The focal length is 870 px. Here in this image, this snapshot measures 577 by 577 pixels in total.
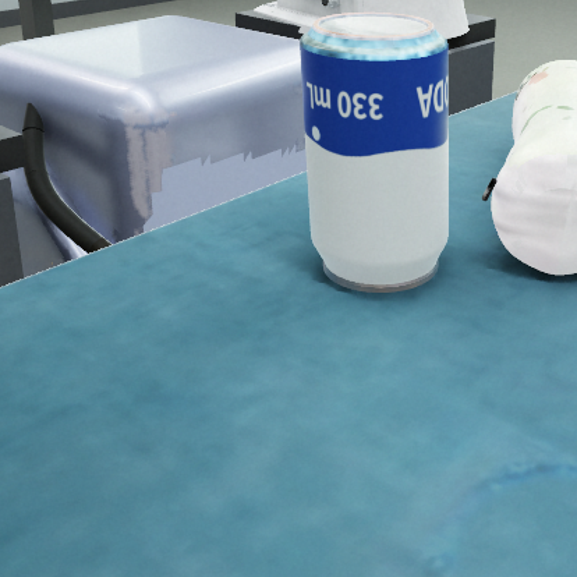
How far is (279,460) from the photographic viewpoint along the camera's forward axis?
0.988 feet

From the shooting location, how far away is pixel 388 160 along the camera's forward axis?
14.03 inches

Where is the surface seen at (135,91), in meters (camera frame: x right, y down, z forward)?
(-0.100, -0.134, 0.601)

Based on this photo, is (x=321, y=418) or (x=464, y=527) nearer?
(x=464, y=527)

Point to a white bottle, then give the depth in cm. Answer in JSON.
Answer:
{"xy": [573, 226], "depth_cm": 37.4}

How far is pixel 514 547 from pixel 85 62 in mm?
504

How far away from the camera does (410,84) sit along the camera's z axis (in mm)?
342

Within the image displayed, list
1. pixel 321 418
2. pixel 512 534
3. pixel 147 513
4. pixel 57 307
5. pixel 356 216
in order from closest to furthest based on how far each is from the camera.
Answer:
pixel 512 534 < pixel 147 513 < pixel 321 418 < pixel 356 216 < pixel 57 307

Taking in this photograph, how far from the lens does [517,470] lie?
0.287 metres

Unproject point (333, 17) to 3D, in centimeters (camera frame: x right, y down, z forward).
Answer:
(1.9, -11.9, 37.5)

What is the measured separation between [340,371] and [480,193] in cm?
18.8

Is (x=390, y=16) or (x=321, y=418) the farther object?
(x=390, y=16)

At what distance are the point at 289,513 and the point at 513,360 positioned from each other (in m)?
0.111

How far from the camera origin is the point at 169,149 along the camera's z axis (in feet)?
2.020

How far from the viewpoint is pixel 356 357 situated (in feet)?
1.147

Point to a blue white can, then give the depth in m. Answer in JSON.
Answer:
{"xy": [404, 114], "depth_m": 0.348}

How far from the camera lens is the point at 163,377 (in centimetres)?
34.7

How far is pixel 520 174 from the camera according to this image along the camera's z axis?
0.374 meters

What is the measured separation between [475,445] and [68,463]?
0.130 m
